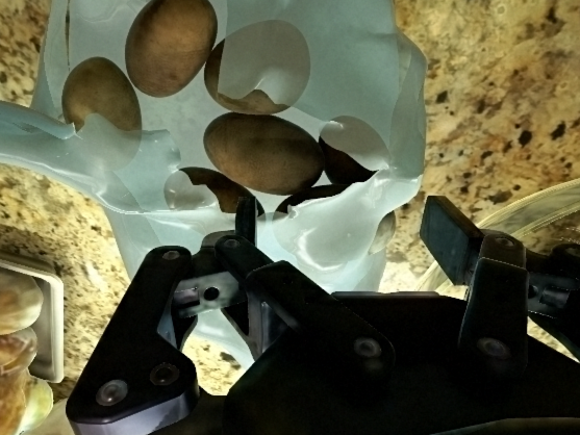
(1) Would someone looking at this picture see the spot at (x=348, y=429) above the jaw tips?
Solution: no
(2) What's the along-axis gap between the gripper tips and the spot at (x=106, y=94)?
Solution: roughly 8.8 cm
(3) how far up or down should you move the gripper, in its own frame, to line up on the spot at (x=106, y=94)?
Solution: 3.8 cm up
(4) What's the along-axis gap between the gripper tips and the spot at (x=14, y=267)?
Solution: roughly 11.9 cm
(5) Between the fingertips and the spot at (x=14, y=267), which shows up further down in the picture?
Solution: the spot at (x=14, y=267)
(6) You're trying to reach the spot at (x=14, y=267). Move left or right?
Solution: left
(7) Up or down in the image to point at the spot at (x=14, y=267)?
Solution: down
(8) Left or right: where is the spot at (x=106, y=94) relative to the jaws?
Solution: left
